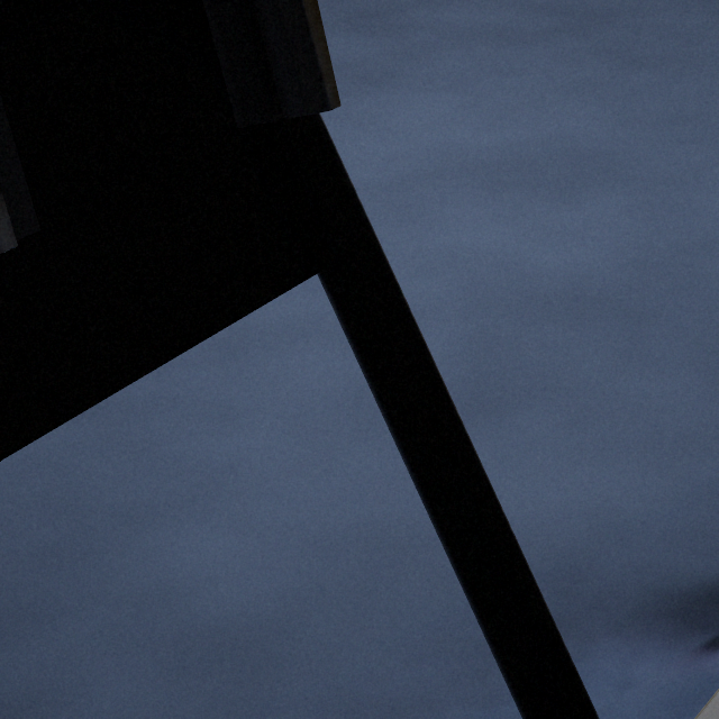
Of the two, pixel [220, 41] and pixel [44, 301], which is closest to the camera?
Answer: pixel [220, 41]
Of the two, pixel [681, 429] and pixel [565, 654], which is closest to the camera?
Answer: pixel [565, 654]
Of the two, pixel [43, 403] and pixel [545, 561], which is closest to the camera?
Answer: pixel [43, 403]
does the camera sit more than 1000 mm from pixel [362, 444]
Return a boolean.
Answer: true
